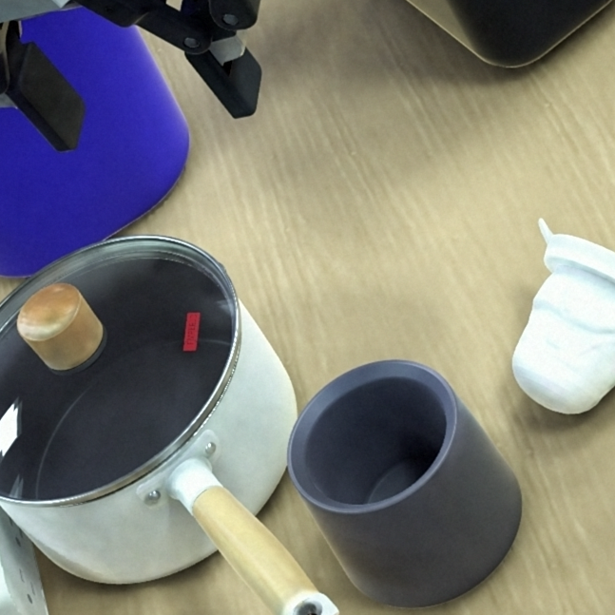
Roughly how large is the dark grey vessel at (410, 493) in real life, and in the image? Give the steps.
Actual size ≈ 11.9 cm
Edge pixels: (334, 379), (473, 588)
Size in pixels = sqrt((473 - 334)^2 + (588 - 379)^2) = 251 px
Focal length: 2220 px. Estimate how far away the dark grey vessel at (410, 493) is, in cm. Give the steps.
Distance = focal length * actual size / size in pixels = 2220 * 11.9 / 251 = 105.3 cm
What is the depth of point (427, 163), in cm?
125.1
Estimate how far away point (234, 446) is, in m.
1.10
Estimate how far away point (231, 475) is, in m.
1.11
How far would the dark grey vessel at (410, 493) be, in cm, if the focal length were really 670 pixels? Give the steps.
Distance = focal length * actual size / size in pixels = 670 * 11.9 / 251 = 31.8 cm
